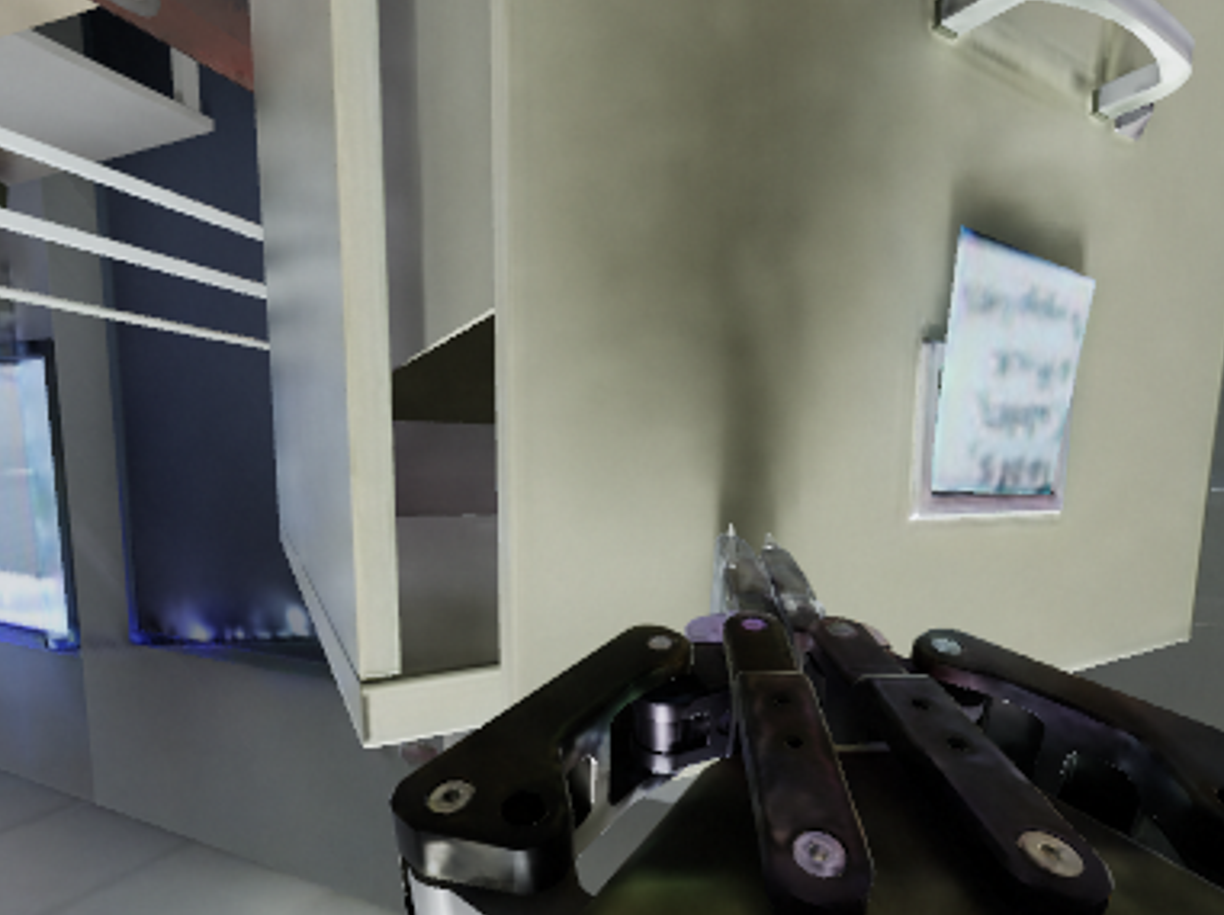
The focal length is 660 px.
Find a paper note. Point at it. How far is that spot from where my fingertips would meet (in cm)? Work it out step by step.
Where the fingertips would meet: pixel (754, 589), depth ≈ 17.2 cm
Paper note: pixel (987, 357), depth ≈ 20.9 cm
Forward = object depth - fingertip depth = 20.9 - 17.2 = 3.7 cm
Right of the fingertips ≈ 8.2 cm
Down from the fingertips ≈ -7.1 cm
Total distance = √(forward² + right² + down²) = √(3.7² + 8.2² + (-7.1)²) = 11.5 cm
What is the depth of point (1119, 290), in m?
0.25
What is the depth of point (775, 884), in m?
0.07
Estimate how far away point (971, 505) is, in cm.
21.8
